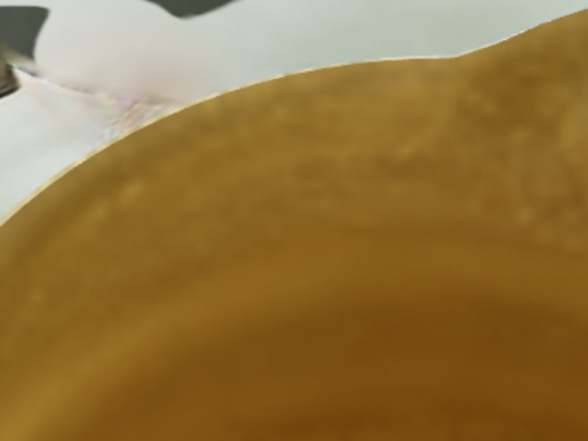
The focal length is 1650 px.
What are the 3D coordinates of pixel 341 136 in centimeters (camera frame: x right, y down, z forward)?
(0.4, -0.8, 15.6)

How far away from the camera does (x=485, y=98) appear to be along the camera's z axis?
0.155 metres

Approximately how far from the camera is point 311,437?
232 mm

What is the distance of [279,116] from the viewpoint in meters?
0.152

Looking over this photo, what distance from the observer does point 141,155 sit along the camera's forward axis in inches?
5.82

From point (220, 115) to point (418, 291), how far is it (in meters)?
0.055

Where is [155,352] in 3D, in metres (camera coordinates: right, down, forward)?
(-0.016, 0.015, 0.190)

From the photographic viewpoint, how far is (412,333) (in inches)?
8.20

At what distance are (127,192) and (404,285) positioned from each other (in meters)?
0.054

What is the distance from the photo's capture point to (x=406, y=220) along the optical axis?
17.0cm

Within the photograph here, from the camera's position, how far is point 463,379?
220mm

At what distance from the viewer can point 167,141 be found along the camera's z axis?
0.487 ft

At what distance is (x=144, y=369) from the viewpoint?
193 millimetres

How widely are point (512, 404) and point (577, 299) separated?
0.125 feet

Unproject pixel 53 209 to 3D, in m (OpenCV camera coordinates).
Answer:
(-0.021, -0.001, 0.144)

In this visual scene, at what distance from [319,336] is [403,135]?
0.055m

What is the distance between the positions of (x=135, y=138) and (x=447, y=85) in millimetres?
29
